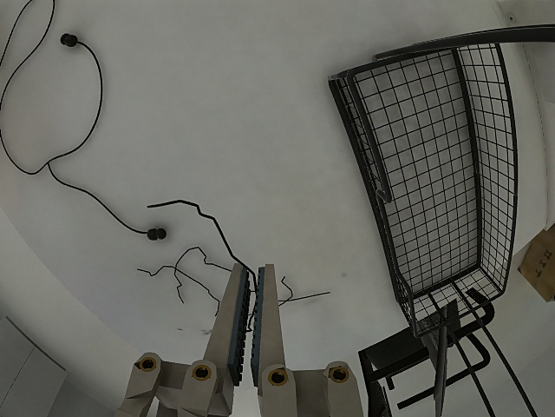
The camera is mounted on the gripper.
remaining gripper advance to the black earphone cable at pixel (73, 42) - 0.089 m.
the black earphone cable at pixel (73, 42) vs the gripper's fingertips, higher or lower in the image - Higher.
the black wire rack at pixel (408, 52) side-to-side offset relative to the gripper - 0.082 m right.
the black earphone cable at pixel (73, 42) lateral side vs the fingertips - Left.
